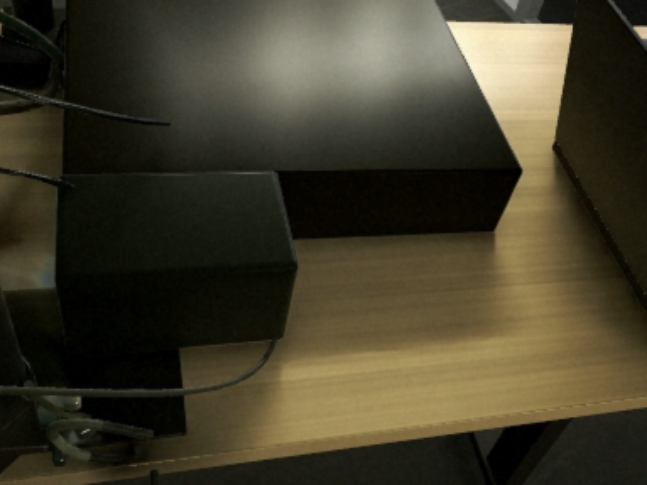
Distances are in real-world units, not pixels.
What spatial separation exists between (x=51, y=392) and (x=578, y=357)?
0.483 metres

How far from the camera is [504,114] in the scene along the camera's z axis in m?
0.940

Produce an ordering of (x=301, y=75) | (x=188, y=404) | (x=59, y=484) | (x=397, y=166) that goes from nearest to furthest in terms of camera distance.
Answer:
(x=59, y=484), (x=188, y=404), (x=397, y=166), (x=301, y=75)

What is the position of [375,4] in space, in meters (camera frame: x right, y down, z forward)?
(0.061, -0.275, 0.890)

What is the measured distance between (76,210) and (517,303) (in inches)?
16.10

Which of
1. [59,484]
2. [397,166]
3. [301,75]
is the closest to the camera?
[59,484]

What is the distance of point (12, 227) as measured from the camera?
27.98 inches

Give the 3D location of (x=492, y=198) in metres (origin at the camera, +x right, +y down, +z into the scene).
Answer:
(0.166, -0.043, 0.752)

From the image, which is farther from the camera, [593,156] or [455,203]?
[593,156]

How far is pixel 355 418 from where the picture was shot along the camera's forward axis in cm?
62.7

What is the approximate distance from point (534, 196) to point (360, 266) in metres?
0.236

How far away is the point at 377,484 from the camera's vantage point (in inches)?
65.39

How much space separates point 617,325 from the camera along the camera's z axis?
73.5 cm

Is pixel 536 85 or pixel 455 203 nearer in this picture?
pixel 455 203

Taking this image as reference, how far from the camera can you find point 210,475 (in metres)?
1.616

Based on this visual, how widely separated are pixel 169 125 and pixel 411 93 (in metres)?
0.249

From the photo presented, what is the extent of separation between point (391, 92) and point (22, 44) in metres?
0.400

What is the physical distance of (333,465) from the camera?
1.674 m

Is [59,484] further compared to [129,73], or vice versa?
[129,73]

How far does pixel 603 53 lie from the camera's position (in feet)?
2.360

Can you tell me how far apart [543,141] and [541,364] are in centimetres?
32.9

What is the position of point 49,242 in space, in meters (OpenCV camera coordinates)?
(-0.246, 0.000, 0.705)

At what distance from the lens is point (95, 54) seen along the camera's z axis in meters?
0.741
